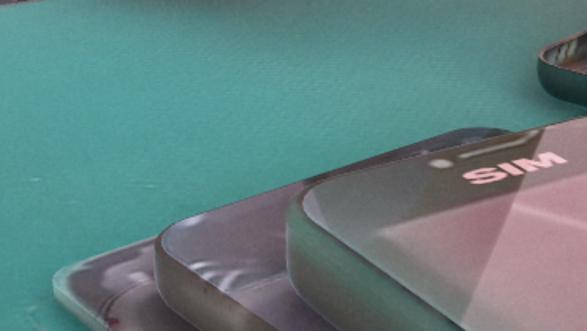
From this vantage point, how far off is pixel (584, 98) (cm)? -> 24.5
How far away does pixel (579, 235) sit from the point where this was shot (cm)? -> 14.0
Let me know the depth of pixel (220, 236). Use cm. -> 16.6
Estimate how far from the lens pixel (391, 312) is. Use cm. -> 12.8
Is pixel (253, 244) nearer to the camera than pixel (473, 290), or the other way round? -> pixel (473, 290)
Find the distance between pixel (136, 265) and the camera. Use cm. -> 17.7
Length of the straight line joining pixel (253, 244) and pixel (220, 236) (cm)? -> 0.5
